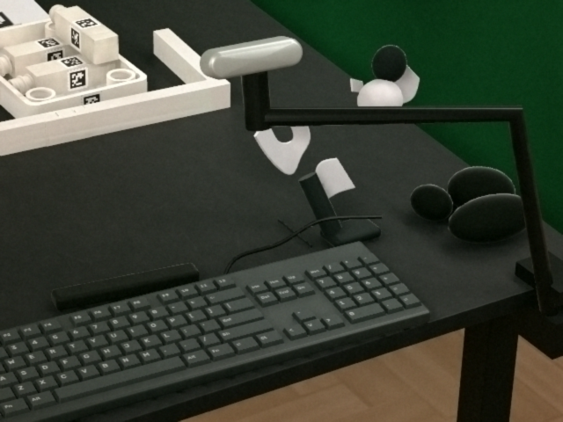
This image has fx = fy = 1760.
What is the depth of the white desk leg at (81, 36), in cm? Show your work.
Physical size ~ 4.1 cm
Edges: (73, 47), (95, 19)
Size in pixels = sqrt((95 - 73)**2 + (47 - 19)**2) = 36 px
Depth = focal length * physical size / size in pixels = 1760 * 4.1 / 36 = 200.4 cm
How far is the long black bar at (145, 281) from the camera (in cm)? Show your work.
Physical size ~ 14.2 cm
Edges: (52, 301), (198, 271)
Size in pixels = sqrt((198 - 52)**2 + (301 - 271)**2) = 149 px
Depth = focal length * physical size / size in pixels = 1760 * 14.2 / 149 = 167.7 cm
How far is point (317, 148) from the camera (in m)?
1.915
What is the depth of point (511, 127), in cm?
154.8
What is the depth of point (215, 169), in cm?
186.7
